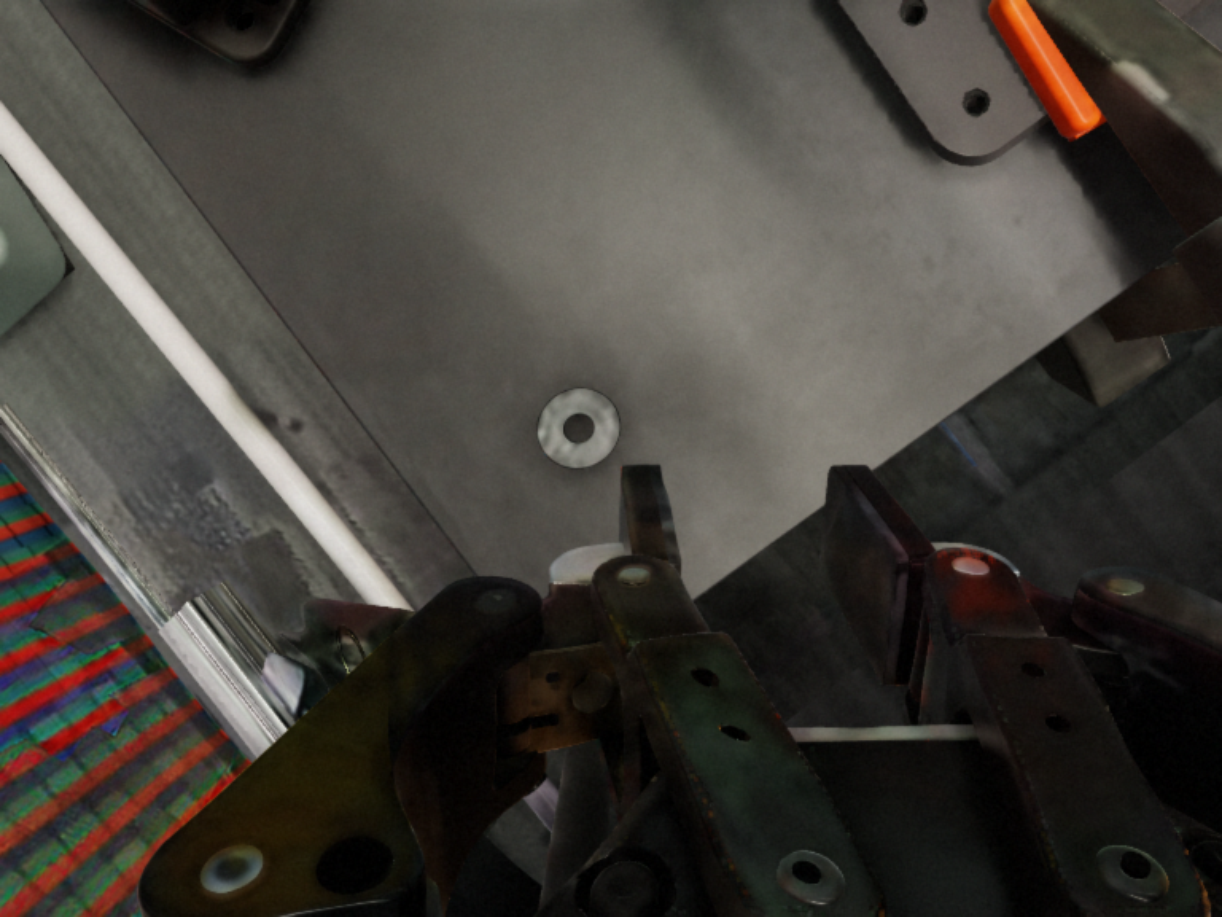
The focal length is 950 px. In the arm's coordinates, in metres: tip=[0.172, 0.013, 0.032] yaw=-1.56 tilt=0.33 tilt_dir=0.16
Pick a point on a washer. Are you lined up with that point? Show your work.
Washer: pixel (572, 400)
Where the gripper would land: (707, 486)
Offset right in the picture: about -0.034 m
Offset up in the picture: about 0.021 m
Picture right, in the arm's axes = (cos(yaw), sin(yaw)) = (cos(-1.56), sin(-1.56)) = (0.011, -1.000)
Picture up, in the arm's axes = (-sin(yaw), cos(yaw)) = (1.000, 0.011)
Move = offset right * picture right + offset up * picture up = -0.034 * (0.011, -1.000) + 0.021 * (1.000, 0.011) = (0.021, 0.034) m
Target = tip + move = (0.172, 0.013) + (0.021, 0.034) = (0.193, 0.047) m
Length of the move = sqrt(0.021^2 + 0.034^2) = 0.040 m
Lined up (within 0.02 m)? 0.040 >= 0.02, so no
